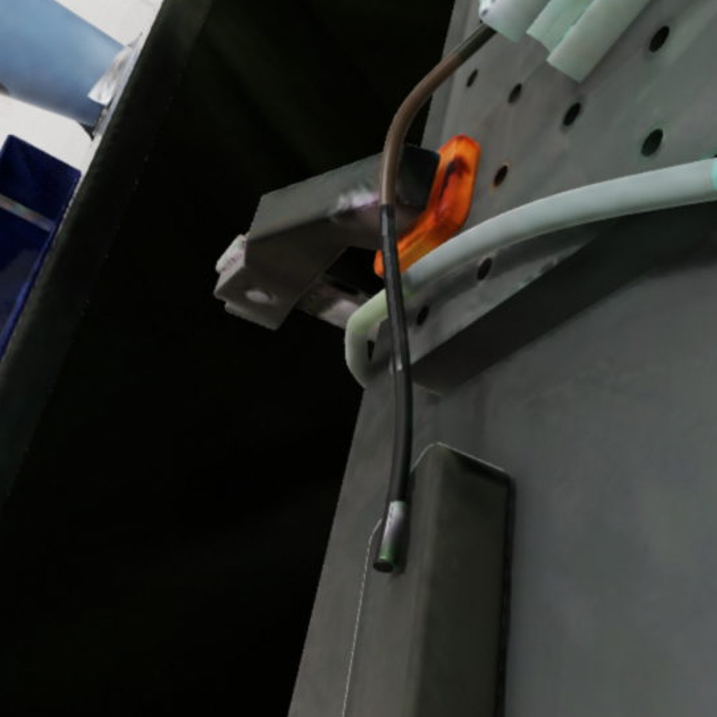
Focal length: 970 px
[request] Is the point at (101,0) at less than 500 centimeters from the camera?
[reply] Yes
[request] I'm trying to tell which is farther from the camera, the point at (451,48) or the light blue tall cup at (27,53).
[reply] The light blue tall cup at (27,53)
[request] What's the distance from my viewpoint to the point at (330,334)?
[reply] 44.9 centimeters
